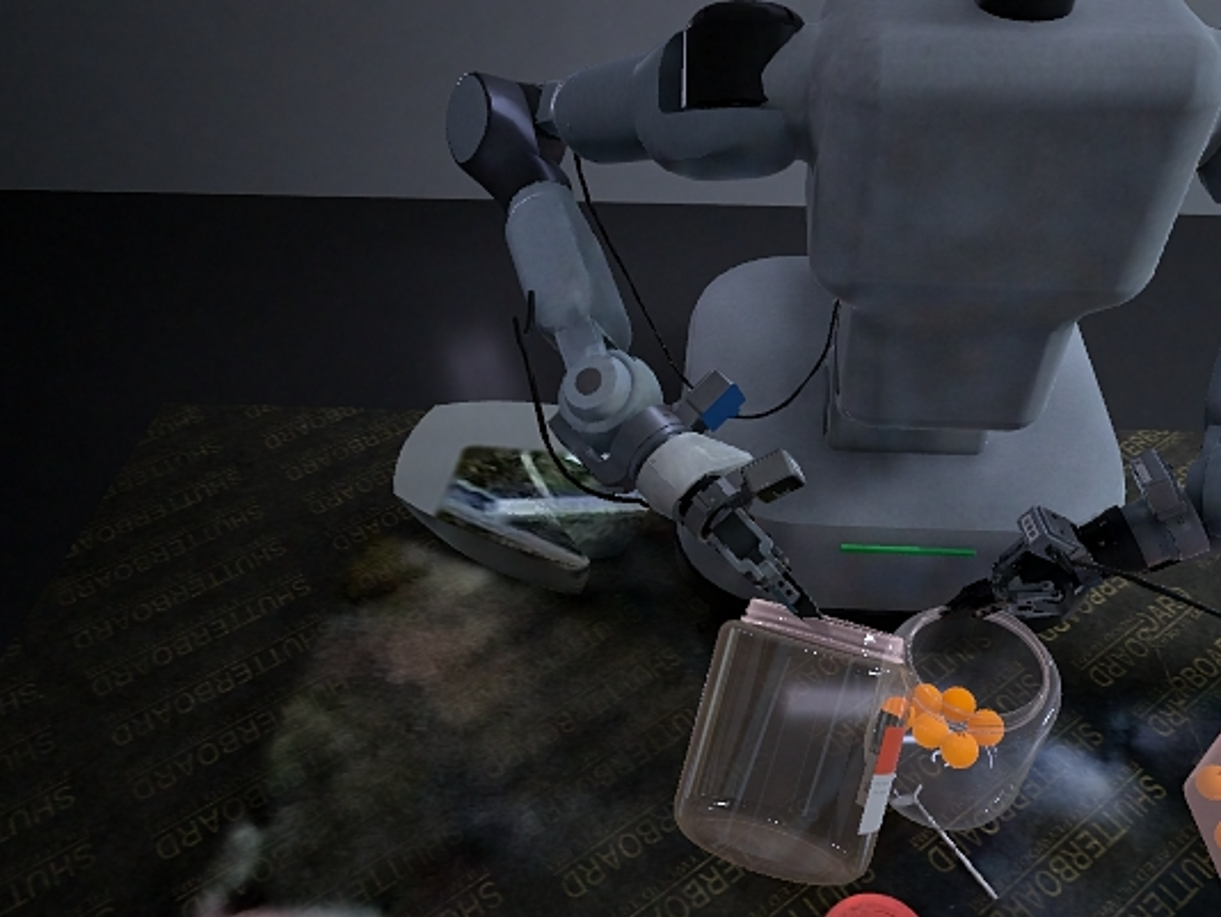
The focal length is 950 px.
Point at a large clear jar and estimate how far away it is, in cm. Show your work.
Location: (822, 710)
Edges: (761, 873), (829, 617)
Apparent size = sqrt((829 - 761)^2 + (873 - 617)^2) = 265 px
Real size: about 20.8 cm
Distance from the camera = focal length * real size / apparent size = 950 * 20.8 / 265 = 74.6 cm
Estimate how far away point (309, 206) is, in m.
2.061
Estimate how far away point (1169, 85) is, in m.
0.680
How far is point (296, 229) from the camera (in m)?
2.000
